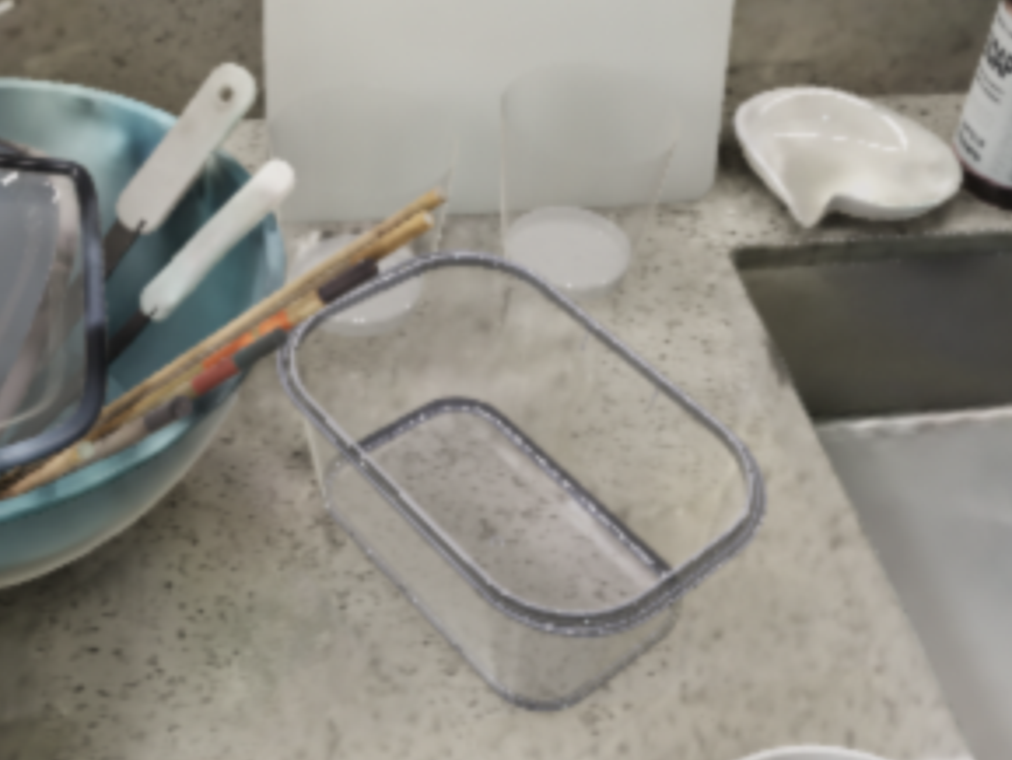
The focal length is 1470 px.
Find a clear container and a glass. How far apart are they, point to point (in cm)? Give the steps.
Clear container: at (555, 562), depth ≈ 62.5 cm
Glass: at (593, 183), depth ≈ 70.1 cm
Gap across the image ≈ 16.1 cm
Depth gap = 70.1 - 62.5 = 7.6 cm
Distance = √(gap across the image² + depth gap²) = √(16.1² + 7.6²) = 17.8 cm
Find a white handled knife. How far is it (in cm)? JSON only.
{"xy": [173, 278], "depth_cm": 61.5}
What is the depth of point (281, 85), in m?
0.75
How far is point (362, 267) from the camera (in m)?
0.51
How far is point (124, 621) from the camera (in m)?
0.58
